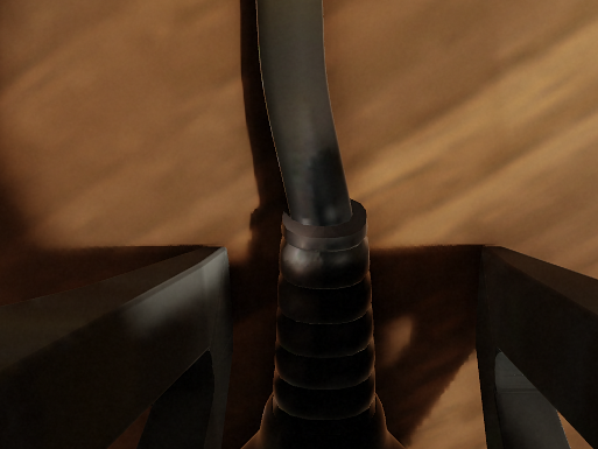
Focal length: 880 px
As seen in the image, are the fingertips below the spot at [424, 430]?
No.
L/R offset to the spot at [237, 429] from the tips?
Maybe 17 mm left.
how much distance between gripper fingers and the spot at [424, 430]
Roughly 29 mm.
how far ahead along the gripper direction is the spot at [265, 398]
The spot at [265, 398] is 5 mm ahead.
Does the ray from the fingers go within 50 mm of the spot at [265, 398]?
yes
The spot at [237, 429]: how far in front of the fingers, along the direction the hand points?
6 mm or so.
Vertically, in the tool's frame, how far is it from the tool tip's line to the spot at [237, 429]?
26 mm down in the wrist view.
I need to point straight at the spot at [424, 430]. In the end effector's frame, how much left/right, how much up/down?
It's 10 mm right and 27 mm down in the gripper's frame.
